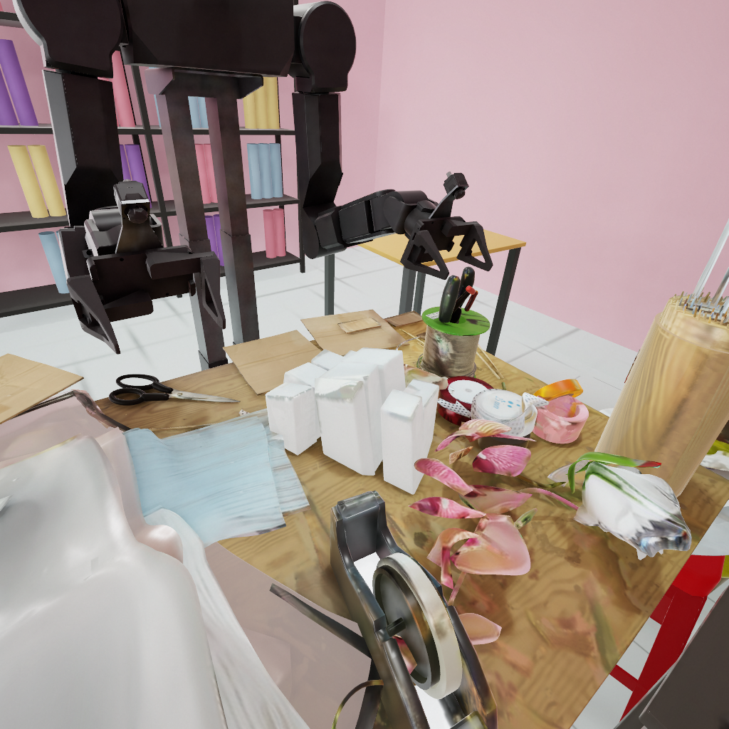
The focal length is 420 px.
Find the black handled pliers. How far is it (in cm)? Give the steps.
Location: (458, 287)
Edge pixels: (448, 321), (470, 267)
Apparent span = sqrt((470 - 448)^2 + (321 - 267)^2) = 58 px
Physical span ≈ 8.4 cm
Depth = focal length * physical span / apparent span = 420 * 8.4 / 58 = 60.8 cm
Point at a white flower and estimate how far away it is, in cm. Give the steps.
Location: (619, 499)
Edge pixels: (618, 455), (638, 559)
Apparent span = sqrt((638 - 618)^2 + (559 - 455)^2) = 106 px
Physical span ≈ 9.8 cm
Depth = focal length * physical span / apparent span = 420 * 9.8 / 106 = 38.8 cm
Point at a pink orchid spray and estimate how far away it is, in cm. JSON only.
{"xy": [490, 537], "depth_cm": 35.9}
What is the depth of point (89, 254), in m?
0.612
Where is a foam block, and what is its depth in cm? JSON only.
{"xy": [354, 409], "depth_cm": 46.1}
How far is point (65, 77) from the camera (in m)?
0.595
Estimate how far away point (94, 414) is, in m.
0.549
